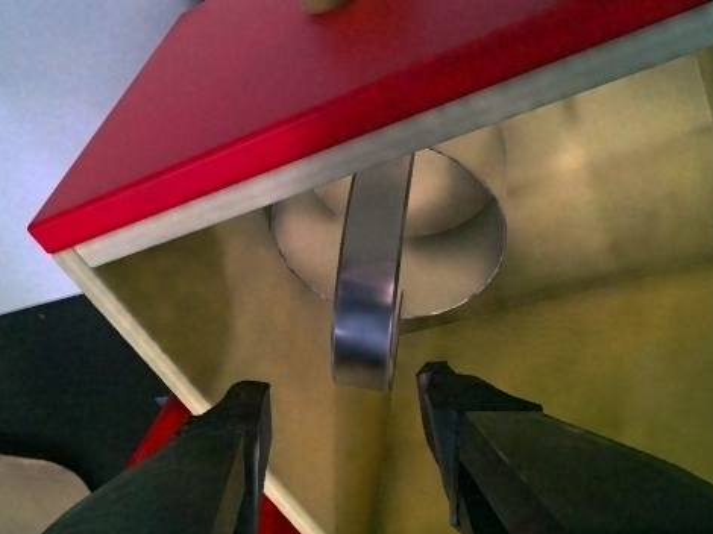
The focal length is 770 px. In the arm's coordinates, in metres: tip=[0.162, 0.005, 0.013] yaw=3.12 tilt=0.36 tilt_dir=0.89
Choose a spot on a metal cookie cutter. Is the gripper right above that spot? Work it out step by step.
Metal cookie cutter: pixel (448, 263)
Going straight down, the gripper lands at: (346, 358)
Offset right in the image: about 0.020 m
Offset up in the image: about -0.024 m, ignoring height (the point only appears above the landing spot because of the viewpoint)
Image right, in the arm's axes = (cos(yaw), sin(yaw)) = (cos(3.12), sin(3.12)) = (-1.000, 0.022)
Image up, in the arm's axes = (-sin(yaw), cos(yaw)) = (-0.022, -1.000)
Move = offset right * image right + offset up * image up = 0.020 * (-1.000, 0.022) + (-0.024) * (-0.022, -1.000) = (-0.019, 0.024) m
New position = tip + move = (0.162, 0.005) + (-0.019, 0.024) = (0.143, 0.029) m
Distance to move = sqrt((-0.019)^2 + 0.024^2) = 0.031 m
Lined up (within 0.02 m)? 0.031 >= 0.02, so no
